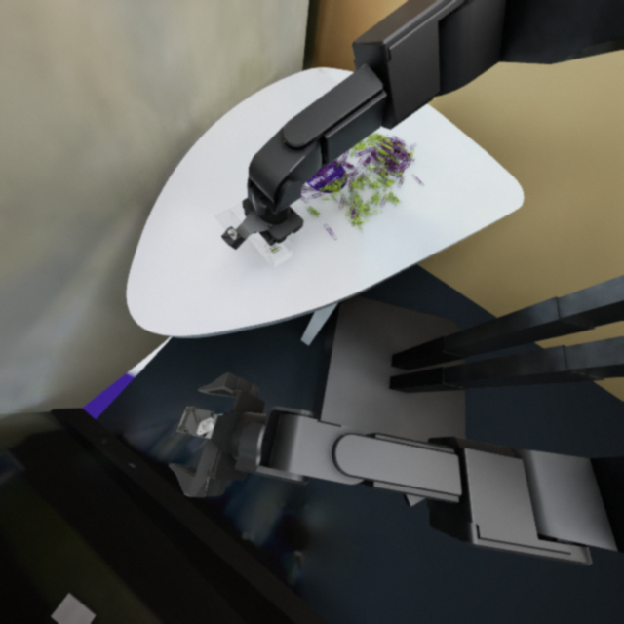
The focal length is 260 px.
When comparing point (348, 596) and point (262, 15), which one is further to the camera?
point (348, 596)

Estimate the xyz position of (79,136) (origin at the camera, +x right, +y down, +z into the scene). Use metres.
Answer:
(-0.407, -0.308, 0.461)

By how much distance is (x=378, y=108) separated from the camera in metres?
0.38

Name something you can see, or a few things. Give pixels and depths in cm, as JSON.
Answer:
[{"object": "grey flat rectangle", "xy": [70, 614], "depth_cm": 59.6}]

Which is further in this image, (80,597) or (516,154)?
(516,154)

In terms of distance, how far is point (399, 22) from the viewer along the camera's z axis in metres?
0.33

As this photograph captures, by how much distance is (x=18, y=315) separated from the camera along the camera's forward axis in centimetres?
58.1

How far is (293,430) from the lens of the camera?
0.985 feet

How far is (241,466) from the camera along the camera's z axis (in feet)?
0.98

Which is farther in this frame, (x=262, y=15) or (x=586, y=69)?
(x=586, y=69)

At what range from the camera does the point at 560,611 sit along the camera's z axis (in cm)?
113.6

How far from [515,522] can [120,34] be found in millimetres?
872

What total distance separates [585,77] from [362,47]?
0.80 metres

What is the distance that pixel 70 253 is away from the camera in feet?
1.90

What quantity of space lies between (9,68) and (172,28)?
0.919ft

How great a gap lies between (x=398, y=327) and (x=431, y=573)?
1.04 m

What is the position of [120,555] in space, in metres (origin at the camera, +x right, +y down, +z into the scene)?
(-0.504, 0.640, 0.693)

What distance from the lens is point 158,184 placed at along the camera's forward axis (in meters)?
0.66
